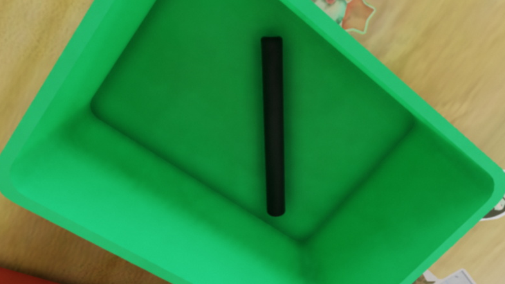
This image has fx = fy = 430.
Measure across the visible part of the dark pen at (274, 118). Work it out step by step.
Actual size ≈ 8.8 cm
Edges: (271, 34), (278, 216)
Size in the image = sqrt((278 - 271)^2 + (216 - 34)^2) = 182 px
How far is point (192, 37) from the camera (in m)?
0.188
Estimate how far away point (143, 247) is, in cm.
15.4
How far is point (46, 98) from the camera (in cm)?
12.3
